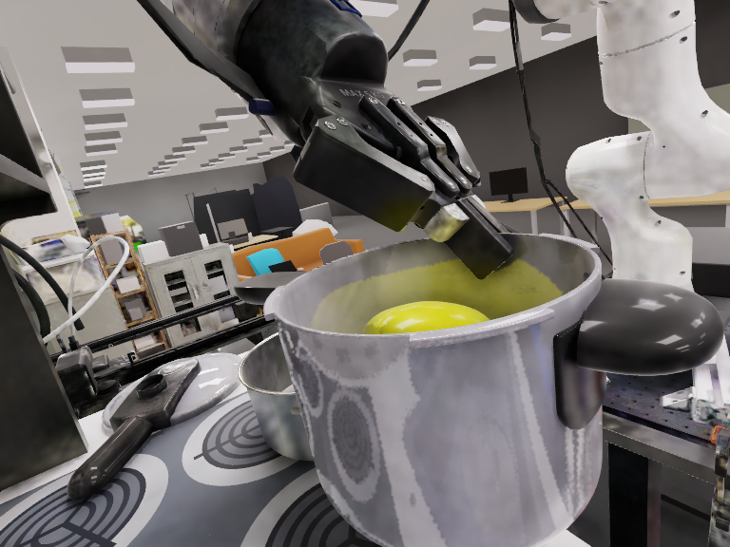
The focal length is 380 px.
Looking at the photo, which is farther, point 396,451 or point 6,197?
point 6,197

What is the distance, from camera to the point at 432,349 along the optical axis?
95 mm

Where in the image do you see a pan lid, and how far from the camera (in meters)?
(172, 380), 0.349 meters

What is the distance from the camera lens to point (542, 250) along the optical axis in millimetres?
168

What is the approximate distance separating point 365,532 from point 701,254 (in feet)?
4.366

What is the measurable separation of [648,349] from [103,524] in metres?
0.296

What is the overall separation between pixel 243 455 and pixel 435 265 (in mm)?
189

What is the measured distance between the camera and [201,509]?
8.88 inches

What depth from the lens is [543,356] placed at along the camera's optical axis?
0.326 ft

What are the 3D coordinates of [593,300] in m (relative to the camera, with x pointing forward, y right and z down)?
(0.109, 0.065, 0.008)

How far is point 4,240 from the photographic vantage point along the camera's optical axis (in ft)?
1.405

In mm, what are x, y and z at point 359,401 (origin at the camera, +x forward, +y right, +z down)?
(107, -1, 36)

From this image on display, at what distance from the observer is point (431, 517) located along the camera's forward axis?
4.37 inches

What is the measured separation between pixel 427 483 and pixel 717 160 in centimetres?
67.2

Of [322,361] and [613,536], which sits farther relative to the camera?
[613,536]

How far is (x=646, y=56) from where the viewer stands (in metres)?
0.508

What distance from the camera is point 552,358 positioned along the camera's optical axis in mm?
101
